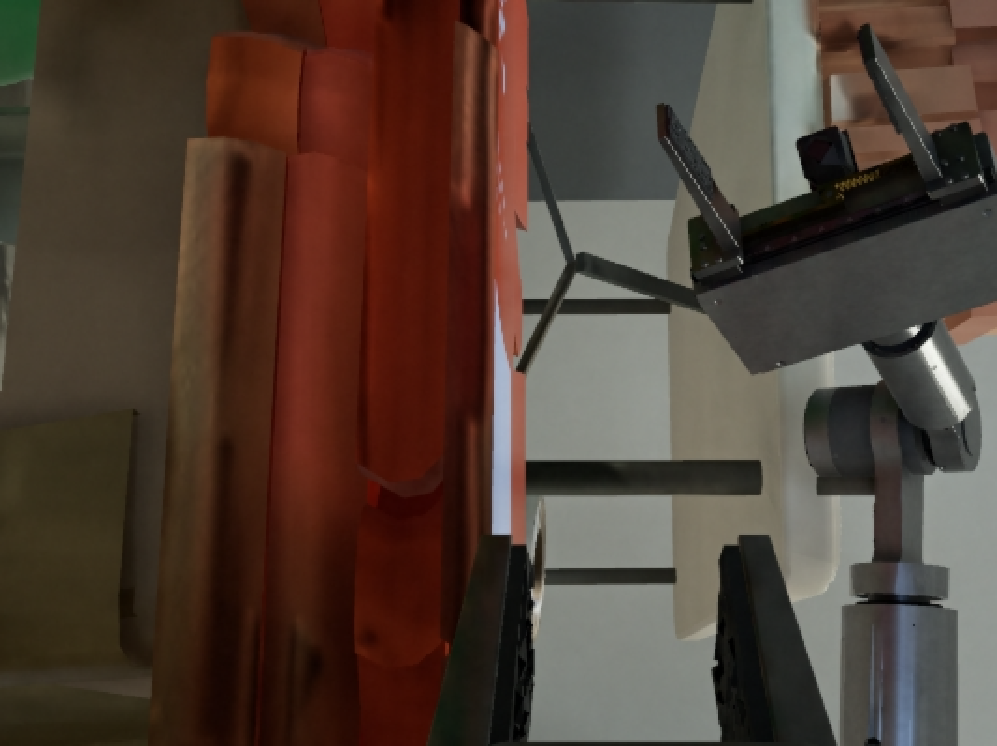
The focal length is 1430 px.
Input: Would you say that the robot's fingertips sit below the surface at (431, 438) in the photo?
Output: Yes
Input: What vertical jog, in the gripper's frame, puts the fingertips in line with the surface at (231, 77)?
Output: Up by 2.9 centimetres
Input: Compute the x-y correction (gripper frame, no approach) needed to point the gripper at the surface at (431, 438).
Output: Left by 4.0 centimetres, down by 3.5 centimetres
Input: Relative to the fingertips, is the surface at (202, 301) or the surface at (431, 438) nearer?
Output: The surface at (431, 438)
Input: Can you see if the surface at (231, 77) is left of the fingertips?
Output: Yes
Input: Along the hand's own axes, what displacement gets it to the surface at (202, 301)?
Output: Left by 9.5 centimetres, down by 1.2 centimetres, forward by 15.1 centimetres
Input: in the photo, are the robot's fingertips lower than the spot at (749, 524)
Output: Yes
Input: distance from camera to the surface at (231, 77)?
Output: 36.1 centimetres
